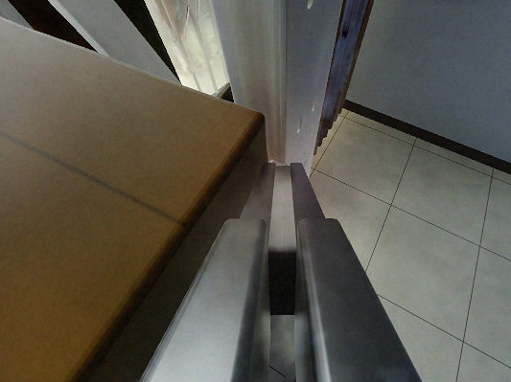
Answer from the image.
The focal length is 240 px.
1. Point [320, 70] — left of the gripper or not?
no
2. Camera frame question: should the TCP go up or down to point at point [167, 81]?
up
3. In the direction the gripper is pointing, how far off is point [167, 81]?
approx. 9 mm
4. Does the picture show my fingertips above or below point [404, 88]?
below
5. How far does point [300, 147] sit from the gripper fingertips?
approx. 67 mm
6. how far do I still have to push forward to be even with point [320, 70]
approx. 48 mm
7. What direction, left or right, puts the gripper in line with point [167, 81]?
left
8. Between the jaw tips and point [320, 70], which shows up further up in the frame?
point [320, 70]
